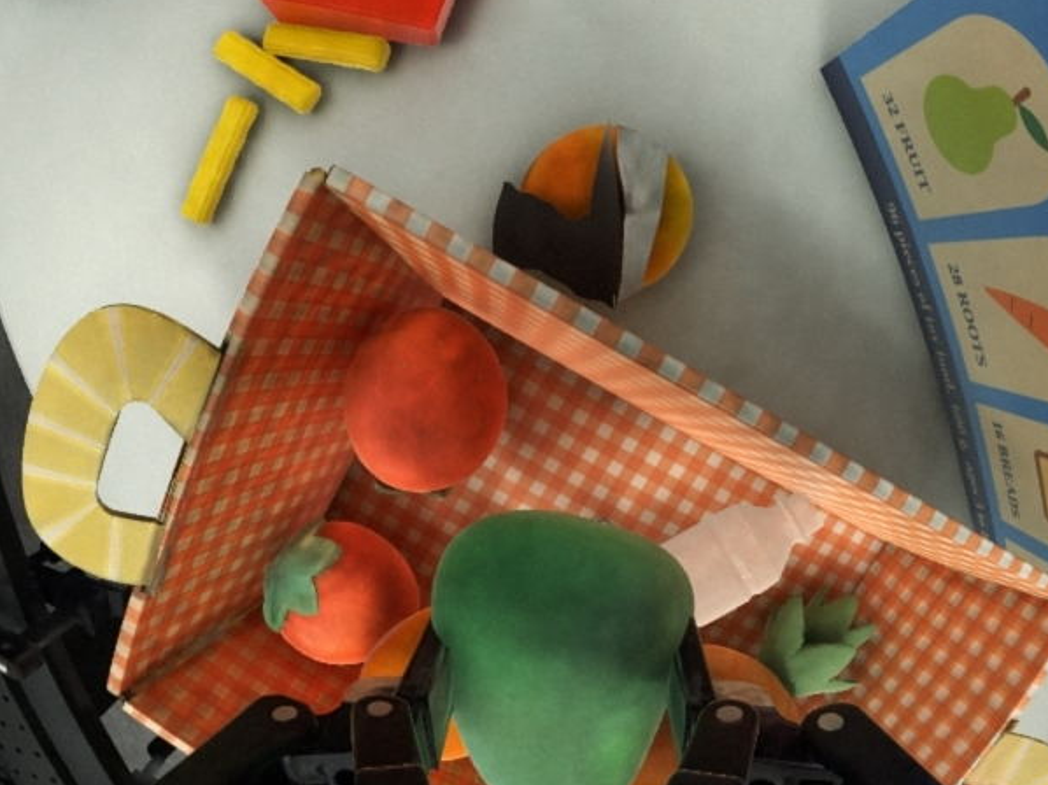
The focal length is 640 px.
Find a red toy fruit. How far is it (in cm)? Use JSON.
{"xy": [449, 372], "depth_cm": 17.5}
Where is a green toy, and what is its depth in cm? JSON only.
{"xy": [526, 605], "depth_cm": 11.8}
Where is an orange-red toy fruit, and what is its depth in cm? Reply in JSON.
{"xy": [325, 570], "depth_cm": 18.1}
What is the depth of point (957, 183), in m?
0.183
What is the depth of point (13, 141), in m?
0.223
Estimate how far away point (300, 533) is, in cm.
19.4
